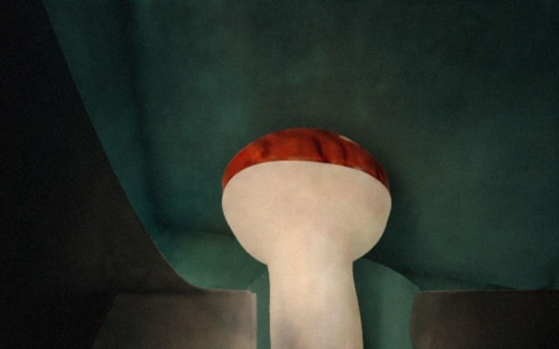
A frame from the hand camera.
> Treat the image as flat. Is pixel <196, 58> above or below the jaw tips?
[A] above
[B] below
[A] above
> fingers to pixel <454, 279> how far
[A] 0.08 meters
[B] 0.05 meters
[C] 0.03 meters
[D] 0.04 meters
[A] 0.08 meters
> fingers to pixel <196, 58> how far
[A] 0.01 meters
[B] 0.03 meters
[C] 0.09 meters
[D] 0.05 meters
[C] 0.09 meters
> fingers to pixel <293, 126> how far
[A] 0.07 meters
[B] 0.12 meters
[A] 0.07 meters
